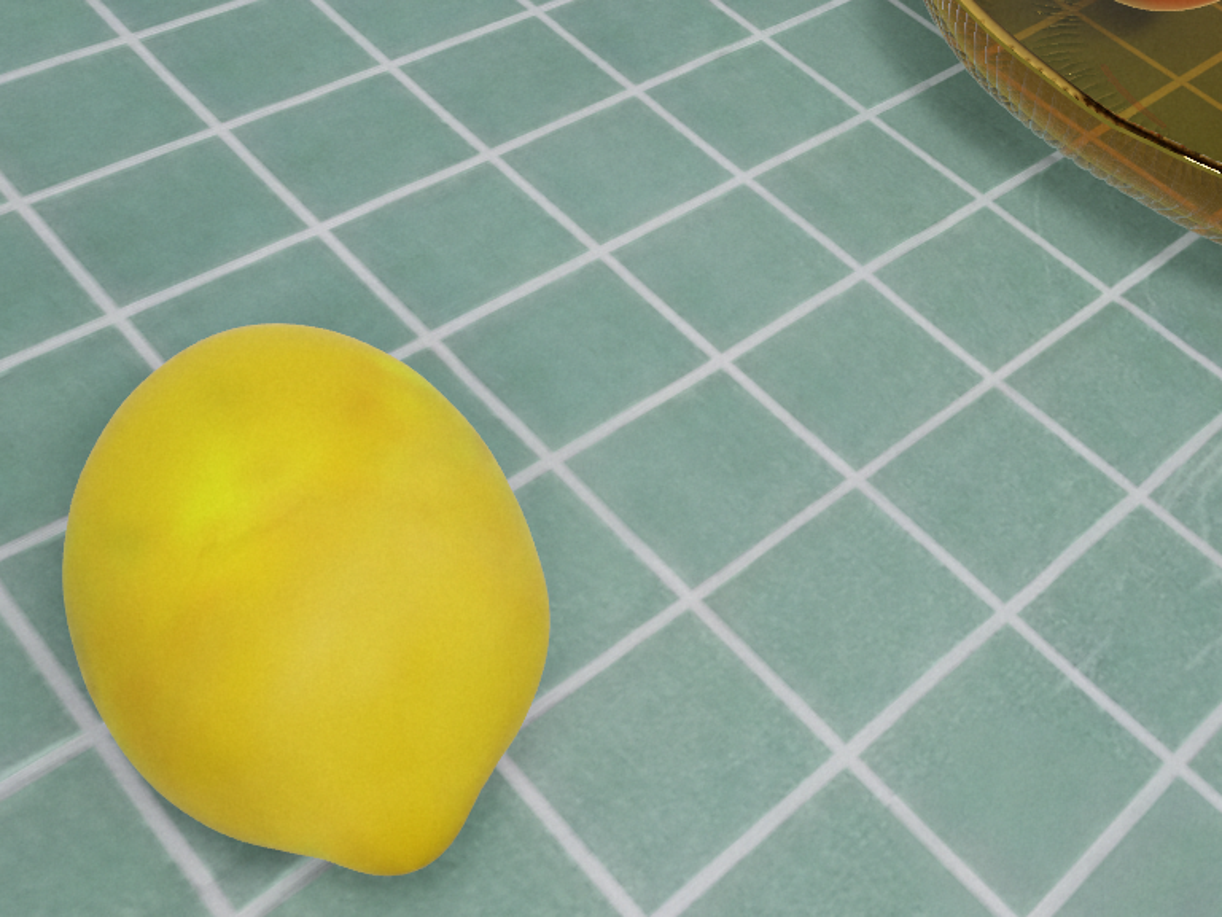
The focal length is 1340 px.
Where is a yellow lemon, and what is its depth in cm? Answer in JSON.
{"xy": [325, 495], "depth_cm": 16.7}
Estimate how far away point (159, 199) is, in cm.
28.5
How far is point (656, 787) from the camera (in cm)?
21.9
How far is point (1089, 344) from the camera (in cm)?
30.3
